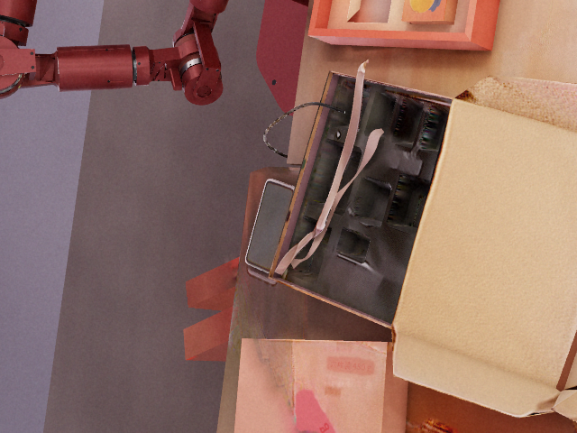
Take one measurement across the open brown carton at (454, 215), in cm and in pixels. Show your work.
True size ≈ 44.5 cm
Endpoints: (426, 386), (476, 82)
Size in the image = √((476 − 426)² + (386 − 82)²) = 308 px
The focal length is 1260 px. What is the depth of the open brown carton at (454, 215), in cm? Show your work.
Depth = focal length × true size / size in the image = 1260 × 44.5 / 308 = 182.0 cm
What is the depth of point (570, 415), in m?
1.723
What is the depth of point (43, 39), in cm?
393.6
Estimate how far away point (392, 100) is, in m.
2.003
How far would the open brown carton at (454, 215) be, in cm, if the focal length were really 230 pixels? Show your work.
Depth = focal length × true size / size in the image = 230 × 44.5 / 308 = 33.2 cm
